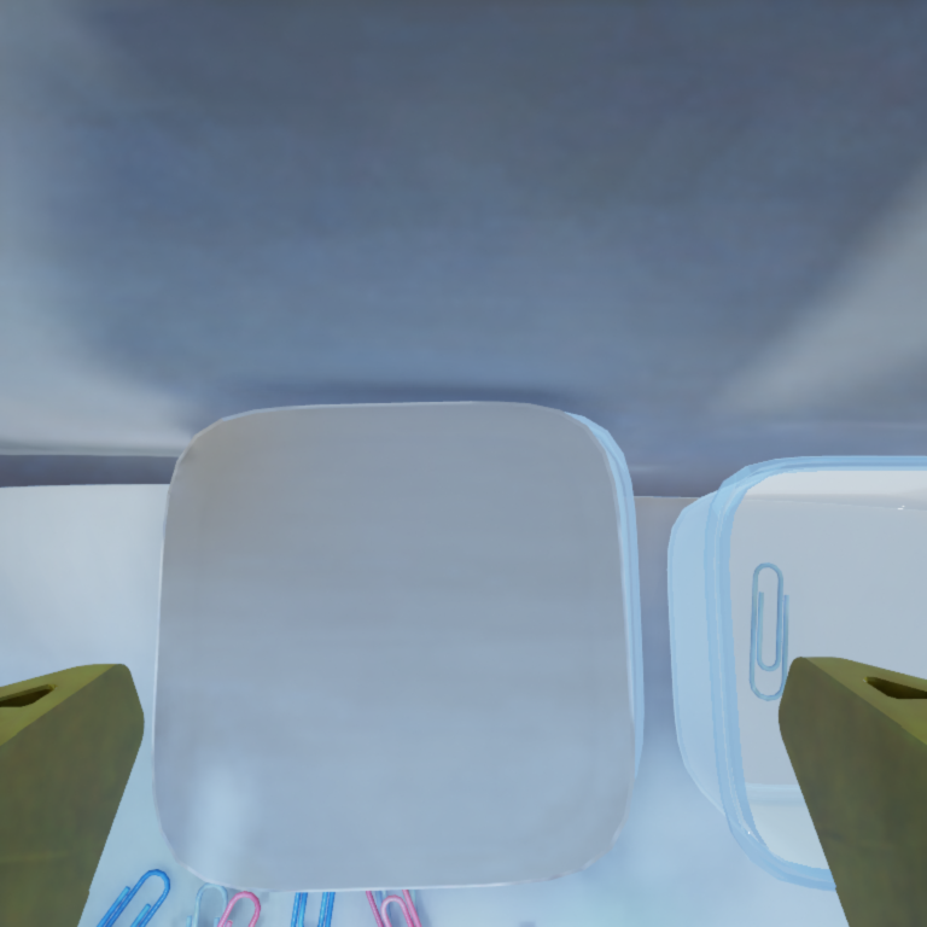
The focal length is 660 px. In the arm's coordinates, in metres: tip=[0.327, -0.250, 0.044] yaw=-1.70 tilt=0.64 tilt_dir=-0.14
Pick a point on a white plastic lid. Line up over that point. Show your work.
White plastic lid: at (487, 703)
Spot straight below the gripper: (456, 672)
Gap right in the picture: about 0.005 m
Gap up in the picture: about -0.005 m
Picture right, in the arm's axes = (cos(yaw), sin(yaw)) = (cos(-1.70), sin(-1.70)) = (-0.129, -0.992)
Picture up, in the arm's axes = (-sin(yaw), cos(yaw)) = (0.992, -0.129)
Move = gap right * picture right + gap up * picture up = 0.005 * (-0.129, -0.992) + (-0.005) * (0.992, -0.129) = (-0.006, -0.004) m
New position = tip + move = (0.327, -0.250) + (-0.006, -0.004) = (0.321, -0.254) m
Length of the move = sqrt((-0.006)^2 + (-0.004)^2) = 0.007 m
Lined up to begin with (within 0.02 m)? 0.007 < 0.02, so yes
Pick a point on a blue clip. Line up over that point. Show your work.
Blue clip: at (165, 885)
Spot straight below the gripper: (456, 672)
Gap right in the picture: about -0.065 m
Gap up in the picture: about -0.051 m
Picture right, in the arm's axes = (cos(yaw), sin(yaw)) = (cos(-1.70), sin(-1.70)) = (-0.129, -0.992)
Picture up, in the arm's axes = (-sin(yaw), cos(yaw)) = (0.992, -0.129)
Move = gap right * picture right + gap up * picture up = -0.065 * (-0.129, -0.992) + (-0.051) * (0.992, -0.129) = (-0.042, 0.071) m
New position = tip + move = (0.327, -0.250) + (-0.042, 0.071) = (0.285, -0.179) m
Length of the move = sqrt((-0.042)^2 + 0.071^2) = 0.082 m
Lined up to begin with (within 0.02 m)? 0.082 >= 0.02, so no
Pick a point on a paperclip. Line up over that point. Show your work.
Paperclip: at (779, 572)
Spot straight below the gripper: (456, 672)
Gap right in the picture: about 0.076 m
Gap up in the picture: about 0.015 m
Picture right, in the arm's axes = (cos(yaw), sin(yaw)) = (cos(-1.70), sin(-1.70)) = (-0.129, -0.992)
Picture up, in the arm's axes = (-sin(yaw), cos(yaw)) = (0.992, -0.129)
Move = gap right * picture right + gap up * picture up = 0.076 * (-0.129, -0.992) + 0.015 * (0.992, -0.129) = (0.005, -0.077) m
New position = tip + move = (0.327, -0.250) + (0.005, -0.077) = (0.332, -0.327) m
Length of the move = sqrt(0.005^2 + (-0.077)^2) = 0.077 m
Lined up to begin with (within 0.02 m)? 0.077 >= 0.02, so no
